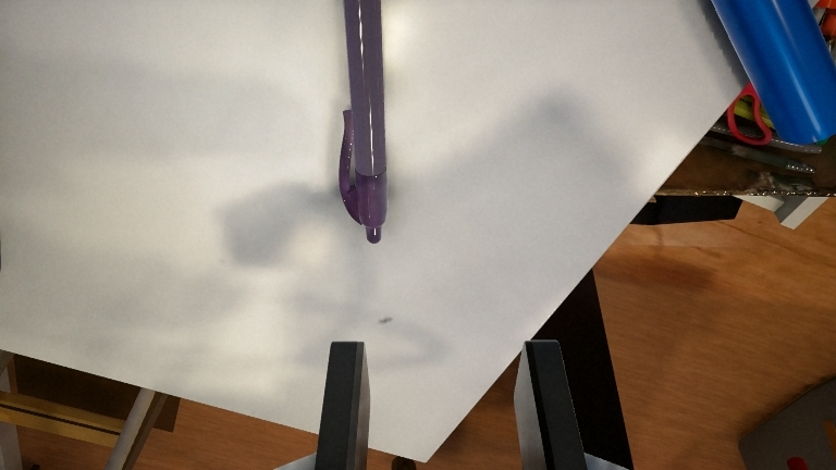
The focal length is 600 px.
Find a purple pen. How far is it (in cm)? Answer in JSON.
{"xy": [365, 192], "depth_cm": 19.9}
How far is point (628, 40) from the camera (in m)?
0.171
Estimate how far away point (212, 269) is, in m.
0.246
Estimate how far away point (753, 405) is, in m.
1.496
